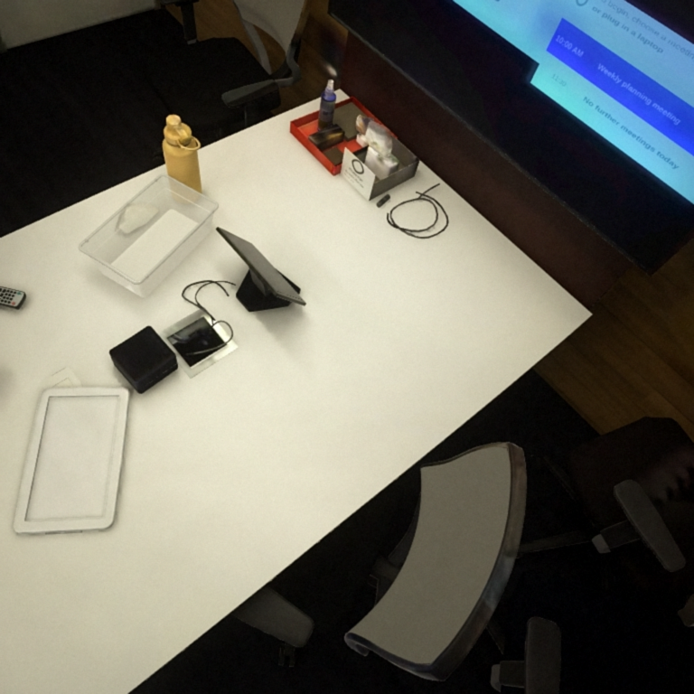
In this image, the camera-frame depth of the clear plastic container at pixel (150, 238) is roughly 1.53 m.
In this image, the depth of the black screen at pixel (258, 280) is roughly 1.42 m.
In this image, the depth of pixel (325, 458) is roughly 1.30 m.
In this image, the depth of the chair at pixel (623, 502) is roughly 1.41 m.
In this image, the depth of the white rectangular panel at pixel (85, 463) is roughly 1.20 m.
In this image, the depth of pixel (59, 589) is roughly 1.08 m.
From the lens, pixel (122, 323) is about 1.39 m away.
